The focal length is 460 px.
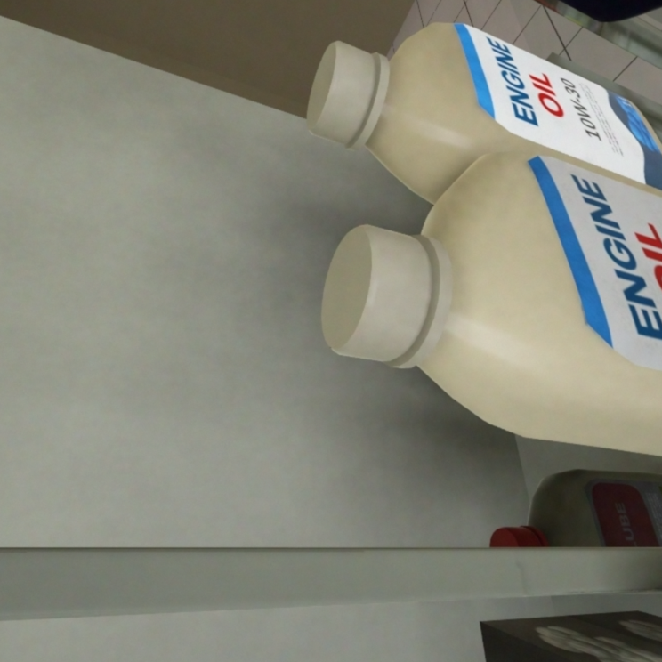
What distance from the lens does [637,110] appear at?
11.75 inches

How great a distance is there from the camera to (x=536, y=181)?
17.4cm

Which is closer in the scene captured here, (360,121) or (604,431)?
(604,431)

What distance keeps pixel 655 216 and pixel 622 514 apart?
344 mm

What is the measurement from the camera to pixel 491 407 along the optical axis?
152 mm

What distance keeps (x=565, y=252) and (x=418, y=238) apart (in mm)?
51

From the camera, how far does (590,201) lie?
0.18m

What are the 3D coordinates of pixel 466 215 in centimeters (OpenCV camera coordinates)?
(4.9, -4.1, 16.2)

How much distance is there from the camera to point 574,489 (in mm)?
423

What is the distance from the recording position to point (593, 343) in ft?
0.47

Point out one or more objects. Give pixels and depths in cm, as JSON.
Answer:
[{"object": "black carton", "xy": [654, 625], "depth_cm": 23.3}]

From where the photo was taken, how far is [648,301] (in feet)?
0.52

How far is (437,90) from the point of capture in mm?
217

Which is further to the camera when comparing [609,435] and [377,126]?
[377,126]

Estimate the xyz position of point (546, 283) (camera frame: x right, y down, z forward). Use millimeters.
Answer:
(70, -15, 147)

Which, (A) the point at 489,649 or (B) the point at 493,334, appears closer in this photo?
(B) the point at 493,334

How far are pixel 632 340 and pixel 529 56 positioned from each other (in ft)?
0.69

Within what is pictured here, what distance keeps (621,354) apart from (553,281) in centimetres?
3.0
